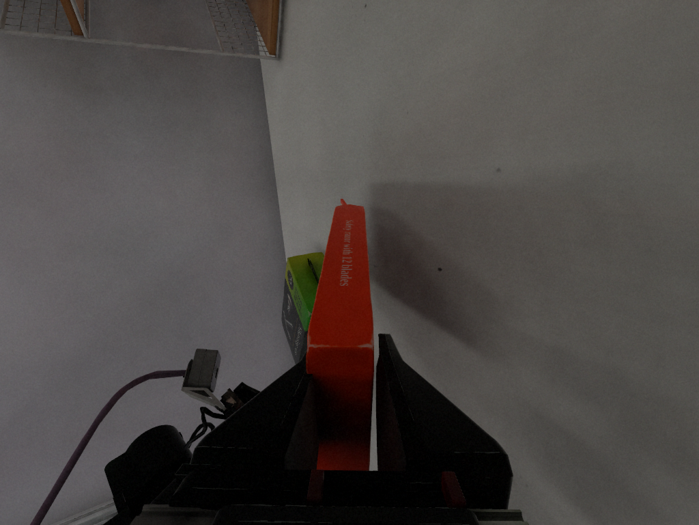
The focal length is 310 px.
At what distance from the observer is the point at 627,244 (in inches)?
5.07

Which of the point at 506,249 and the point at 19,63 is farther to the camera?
the point at 19,63

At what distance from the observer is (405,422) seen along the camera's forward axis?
3.51 inches

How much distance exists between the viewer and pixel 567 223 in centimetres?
14.8

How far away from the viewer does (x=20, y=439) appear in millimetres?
589

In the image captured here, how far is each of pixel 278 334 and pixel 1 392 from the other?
500 mm

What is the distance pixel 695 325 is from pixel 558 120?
0.098 metres

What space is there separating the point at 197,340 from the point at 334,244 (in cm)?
63.0

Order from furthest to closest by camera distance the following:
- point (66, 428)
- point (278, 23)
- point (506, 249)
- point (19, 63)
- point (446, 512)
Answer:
point (66, 428) > point (19, 63) > point (278, 23) > point (506, 249) > point (446, 512)

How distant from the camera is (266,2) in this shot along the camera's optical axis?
0.442 metres

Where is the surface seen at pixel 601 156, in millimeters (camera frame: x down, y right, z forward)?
(-44, 106, 132)

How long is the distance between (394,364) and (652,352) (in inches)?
4.21

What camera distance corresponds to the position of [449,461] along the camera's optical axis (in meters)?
0.077

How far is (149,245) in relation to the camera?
612mm

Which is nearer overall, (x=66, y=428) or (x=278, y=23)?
(x=278, y=23)

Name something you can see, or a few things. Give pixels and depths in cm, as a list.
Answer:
- white wire shelf (5, 11): 36.8 cm
- shelf board (267, 17): 45.2 cm
- orange shaving razor box (332, 343): 10.8 cm

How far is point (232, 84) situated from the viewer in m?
0.615

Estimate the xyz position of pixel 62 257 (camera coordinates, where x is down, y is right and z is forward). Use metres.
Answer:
(-0.009, -0.513, 0.558)
